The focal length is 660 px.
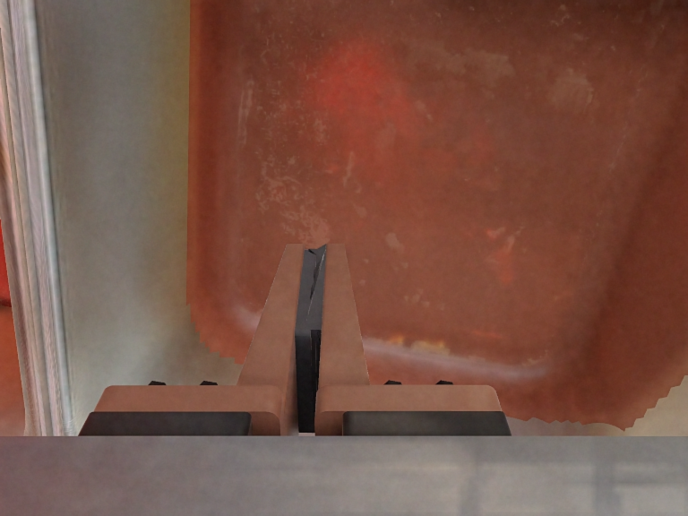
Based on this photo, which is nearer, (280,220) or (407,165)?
(407,165)

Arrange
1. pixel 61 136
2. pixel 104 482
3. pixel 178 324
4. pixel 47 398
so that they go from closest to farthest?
pixel 104 482
pixel 61 136
pixel 47 398
pixel 178 324

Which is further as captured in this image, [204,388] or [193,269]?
[193,269]

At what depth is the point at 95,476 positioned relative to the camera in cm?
8.0

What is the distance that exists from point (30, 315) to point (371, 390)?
18.7cm

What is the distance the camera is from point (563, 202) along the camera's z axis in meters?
0.344

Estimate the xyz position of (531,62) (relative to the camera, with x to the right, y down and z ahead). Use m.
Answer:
(0.090, -0.094, 0.317)

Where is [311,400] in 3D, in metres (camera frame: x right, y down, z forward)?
(-0.007, 0.028, 0.132)

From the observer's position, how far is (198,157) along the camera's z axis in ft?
1.089

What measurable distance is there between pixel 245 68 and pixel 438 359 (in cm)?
19.8

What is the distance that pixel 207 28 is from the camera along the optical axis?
310mm

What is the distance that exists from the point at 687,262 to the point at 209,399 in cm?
23.9

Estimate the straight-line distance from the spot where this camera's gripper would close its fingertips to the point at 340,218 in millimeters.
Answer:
209

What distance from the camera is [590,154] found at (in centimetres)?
33.1

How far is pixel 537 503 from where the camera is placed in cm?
7.6

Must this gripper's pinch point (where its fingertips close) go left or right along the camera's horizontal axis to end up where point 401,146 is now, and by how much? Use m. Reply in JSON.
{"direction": "right", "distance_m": 0.037}

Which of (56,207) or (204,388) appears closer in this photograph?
(204,388)

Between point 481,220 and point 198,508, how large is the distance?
0.299m

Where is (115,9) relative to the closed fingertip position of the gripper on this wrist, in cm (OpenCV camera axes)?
(-7.4, -9.7, 7.3)

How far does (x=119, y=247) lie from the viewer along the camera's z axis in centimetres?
27.5

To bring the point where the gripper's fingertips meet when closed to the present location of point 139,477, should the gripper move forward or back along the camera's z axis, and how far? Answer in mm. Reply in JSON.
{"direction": "back", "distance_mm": 82}

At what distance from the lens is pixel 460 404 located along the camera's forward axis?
96mm

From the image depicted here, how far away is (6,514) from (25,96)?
0.541 feet

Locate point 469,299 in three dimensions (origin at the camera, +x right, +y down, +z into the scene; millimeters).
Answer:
(72, 24, 378)

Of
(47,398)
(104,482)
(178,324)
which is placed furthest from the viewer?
(178,324)

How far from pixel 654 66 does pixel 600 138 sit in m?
0.040

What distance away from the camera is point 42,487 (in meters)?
0.078
